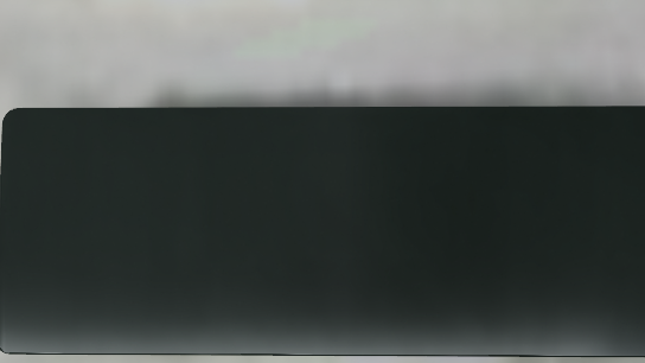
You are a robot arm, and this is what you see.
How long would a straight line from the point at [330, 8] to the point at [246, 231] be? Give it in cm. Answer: 2.2 cm
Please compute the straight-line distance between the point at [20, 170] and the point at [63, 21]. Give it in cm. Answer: 1.4 cm
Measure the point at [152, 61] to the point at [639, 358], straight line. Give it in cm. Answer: 5.0 cm
